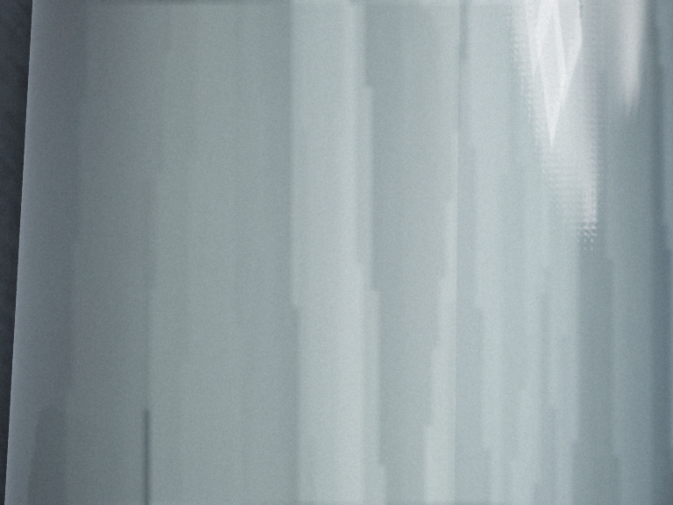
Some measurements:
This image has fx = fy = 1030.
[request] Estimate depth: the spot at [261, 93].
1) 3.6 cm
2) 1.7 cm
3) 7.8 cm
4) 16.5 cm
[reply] 3
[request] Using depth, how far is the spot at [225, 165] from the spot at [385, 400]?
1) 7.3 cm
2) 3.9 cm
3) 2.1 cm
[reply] 3
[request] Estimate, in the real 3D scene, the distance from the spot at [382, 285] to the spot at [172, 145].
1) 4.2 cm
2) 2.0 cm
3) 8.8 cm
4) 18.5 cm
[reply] 2
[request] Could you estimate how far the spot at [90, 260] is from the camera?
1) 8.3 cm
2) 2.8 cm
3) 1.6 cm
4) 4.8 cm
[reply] 1
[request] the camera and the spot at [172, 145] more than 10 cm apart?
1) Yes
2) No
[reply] 2
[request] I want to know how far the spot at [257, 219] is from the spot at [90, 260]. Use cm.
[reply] 1.6 cm
